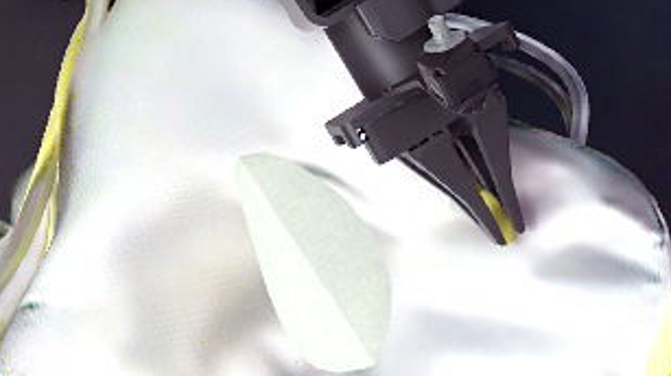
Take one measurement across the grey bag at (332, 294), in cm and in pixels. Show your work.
Real span ≈ 12.7 cm
Edge pixels: (289, 159), (356, 369)
Span in the image = √((356 − 289)² + (369 − 159)²) = 220 px
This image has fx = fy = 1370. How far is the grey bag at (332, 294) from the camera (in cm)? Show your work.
Depth = focal length × real span / span in the image = 1370 × 12.7 / 220 = 79.1 cm
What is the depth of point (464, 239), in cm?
74.5
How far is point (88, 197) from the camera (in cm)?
77.3
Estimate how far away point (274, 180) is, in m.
0.781
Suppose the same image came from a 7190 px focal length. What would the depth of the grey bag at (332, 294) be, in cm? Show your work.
Depth = focal length × real span / span in the image = 7190 × 12.7 / 220 = 415.1 cm
